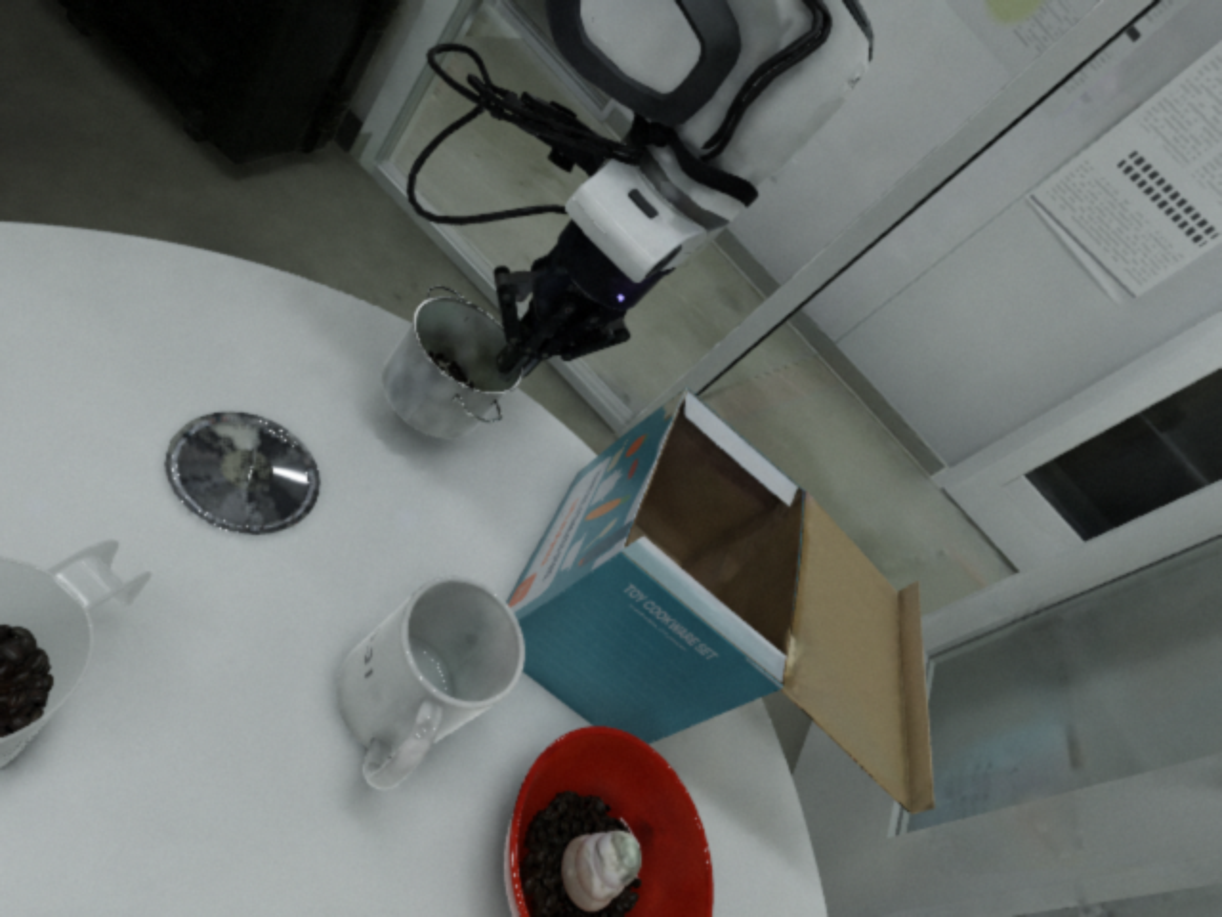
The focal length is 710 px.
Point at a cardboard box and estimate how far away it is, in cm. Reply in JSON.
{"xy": [739, 572], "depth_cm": 63.9}
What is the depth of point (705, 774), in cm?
61.1
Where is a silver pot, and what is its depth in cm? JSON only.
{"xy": [463, 335], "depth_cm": 60.6}
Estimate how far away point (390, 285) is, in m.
1.823
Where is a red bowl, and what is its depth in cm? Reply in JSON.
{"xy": [686, 856], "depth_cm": 50.0}
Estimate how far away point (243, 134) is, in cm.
156.3
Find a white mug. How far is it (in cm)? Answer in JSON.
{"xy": [390, 673], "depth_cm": 40.4}
